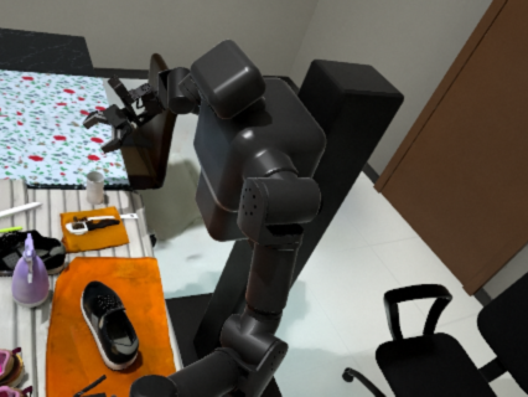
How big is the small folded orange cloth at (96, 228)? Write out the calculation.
True size ~ 17.4 cm
Edge pixels: (63, 234), (123, 225)
Size in pixels = sqrt((123 - 63)**2 + (234 - 225)**2) = 61 px
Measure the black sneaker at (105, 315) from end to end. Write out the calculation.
True size ~ 23.3 cm
Edge pixels: (90, 281), (128, 367)
Size in pixels = sqrt((128 - 90)**2 + (367 - 281)**2) = 94 px
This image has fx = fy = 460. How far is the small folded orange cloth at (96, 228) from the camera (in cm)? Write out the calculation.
Depth = focal length * true size / size in pixels = 460 * 17.4 / 61 = 131.2 cm
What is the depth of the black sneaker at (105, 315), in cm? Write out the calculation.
Depth = focal length * true size / size in pixels = 460 * 23.3 / 94 = 114.0 cm
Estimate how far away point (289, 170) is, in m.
0.853
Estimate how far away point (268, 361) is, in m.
0.857
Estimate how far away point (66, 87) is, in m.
1.847
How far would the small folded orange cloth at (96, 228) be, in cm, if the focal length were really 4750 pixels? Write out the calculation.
Depth = focal length * true size / size in pixels = 4750 * 17.4 / 61 = 1354.9 cm
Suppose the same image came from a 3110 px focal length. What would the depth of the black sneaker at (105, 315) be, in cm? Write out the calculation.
Depth = focal length * true size / size in pixels = 3110 * 23.3 / 94 = 770.9 cm
